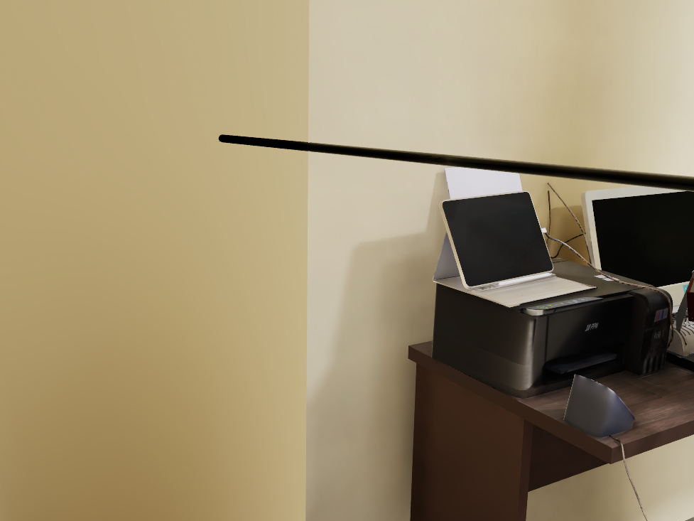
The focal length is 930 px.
[request] Quick one: is the dark wedge-shaped electronic gadget at pixel (604, 419) under 0.2 feet wide? Answer yes or no.
[reply] No
[request] the depth at the beige cable at pixel (543, 229)? Reply in plain English.
[reply] Roughly 6.5 feet.
[request] The black tablet or the dark wedge-shaped electronic gadget at pixel (604, 419), farther from camera? Reply in plain English.
[reply] The black tablet, it's more distant.
